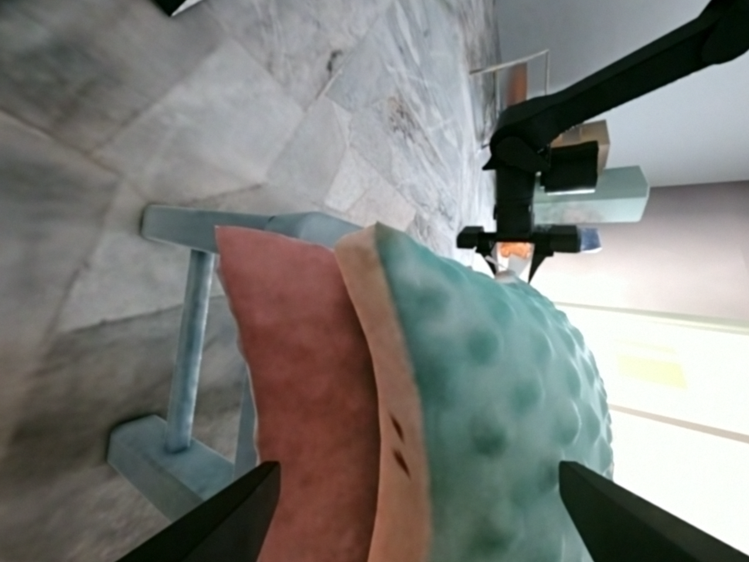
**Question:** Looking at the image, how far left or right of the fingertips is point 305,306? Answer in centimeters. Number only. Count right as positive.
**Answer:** -4.8

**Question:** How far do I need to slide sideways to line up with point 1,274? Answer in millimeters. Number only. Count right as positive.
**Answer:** -383

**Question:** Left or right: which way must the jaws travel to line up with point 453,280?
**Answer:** right

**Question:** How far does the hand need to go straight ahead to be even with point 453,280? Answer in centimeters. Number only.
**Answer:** 1.4

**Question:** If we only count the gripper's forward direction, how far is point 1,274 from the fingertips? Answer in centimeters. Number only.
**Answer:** 17.4

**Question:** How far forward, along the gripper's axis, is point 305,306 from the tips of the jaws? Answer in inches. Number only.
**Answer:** 1.8

